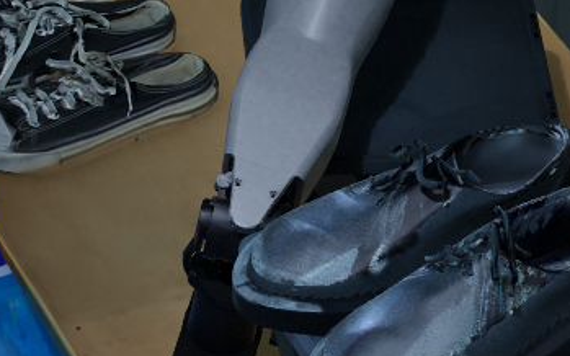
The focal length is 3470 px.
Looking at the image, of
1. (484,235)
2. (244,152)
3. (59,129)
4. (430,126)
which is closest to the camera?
(484,235)

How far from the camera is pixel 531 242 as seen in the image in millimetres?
2571

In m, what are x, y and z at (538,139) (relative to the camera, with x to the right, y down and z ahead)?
(0.191, -0.029, 2.619)

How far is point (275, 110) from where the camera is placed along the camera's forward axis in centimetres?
281.6

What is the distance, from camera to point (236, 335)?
287.4 cm

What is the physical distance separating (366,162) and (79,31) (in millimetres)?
436

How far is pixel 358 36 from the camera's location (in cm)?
285.8

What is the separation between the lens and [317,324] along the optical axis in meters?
2.56

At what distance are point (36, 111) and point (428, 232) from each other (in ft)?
2.51

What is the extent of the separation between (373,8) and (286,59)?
9.0cm

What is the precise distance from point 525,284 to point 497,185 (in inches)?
6.41

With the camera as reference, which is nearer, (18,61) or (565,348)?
(565,348)

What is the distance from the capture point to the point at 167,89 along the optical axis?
128.34 inches

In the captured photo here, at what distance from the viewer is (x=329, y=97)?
2.82 metres

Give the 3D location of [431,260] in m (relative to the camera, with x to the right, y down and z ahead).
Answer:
(0.107, 0.060, 2.519)

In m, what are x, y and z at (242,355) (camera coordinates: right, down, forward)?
(-0.035, 0.148, 2.893)

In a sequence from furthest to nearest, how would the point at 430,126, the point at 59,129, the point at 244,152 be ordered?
the point at 59,129 → the point at 430,126 → the point at 244,152

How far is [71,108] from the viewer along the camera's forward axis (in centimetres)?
323.0

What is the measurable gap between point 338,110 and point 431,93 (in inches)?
9.50

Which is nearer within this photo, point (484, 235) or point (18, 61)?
point (484, 235)

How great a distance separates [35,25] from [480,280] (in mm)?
893

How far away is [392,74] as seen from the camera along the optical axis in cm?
306.5
